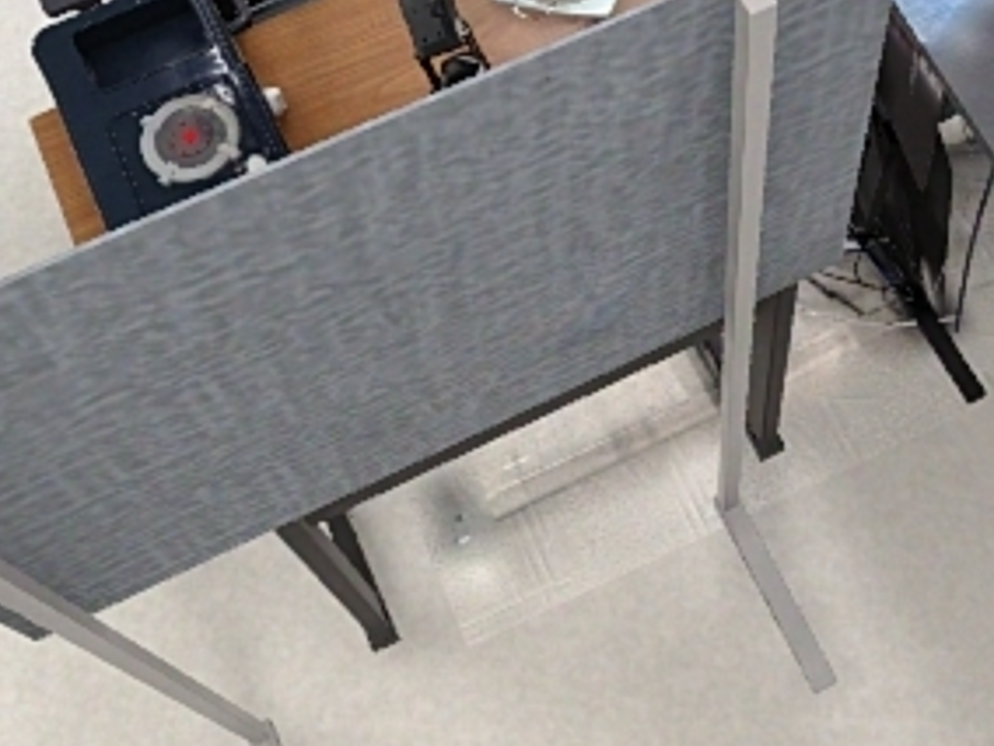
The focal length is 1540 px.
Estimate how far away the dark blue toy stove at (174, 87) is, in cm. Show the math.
Physical size ≈ 16.1 cm
Opposite edges: (67, 133), (243, 59)
Size in the image = √((243 - 67)² + (133 - 59)²) = 191 px
Distance = focal length × physical size / size in the image = 1540 × 16.1 / 191 = 129.8 cm
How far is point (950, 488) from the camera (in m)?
1.903
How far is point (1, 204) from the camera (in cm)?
210.8
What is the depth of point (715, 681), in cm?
180.8
